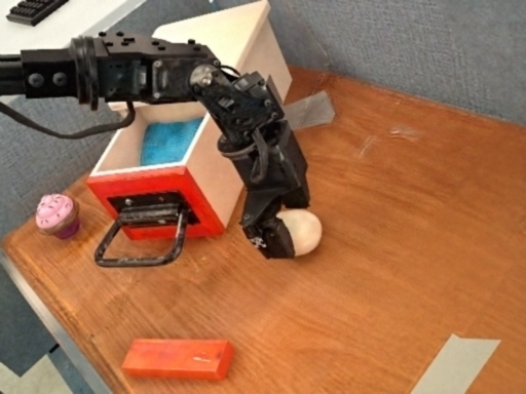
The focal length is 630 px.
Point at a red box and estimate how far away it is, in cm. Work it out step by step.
Position in the image: (139, 355)
Edges: (177, 339), (177, 378)
Size in pixels = 378 - 339 = 39 px
Real size ~ 3.1 cm
Depth = focal length * real size / size in pixels = 630 * 3.1 / 39 = 50.1 cm
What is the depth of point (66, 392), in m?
1.49
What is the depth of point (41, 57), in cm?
39.8
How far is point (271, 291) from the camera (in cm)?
52.9
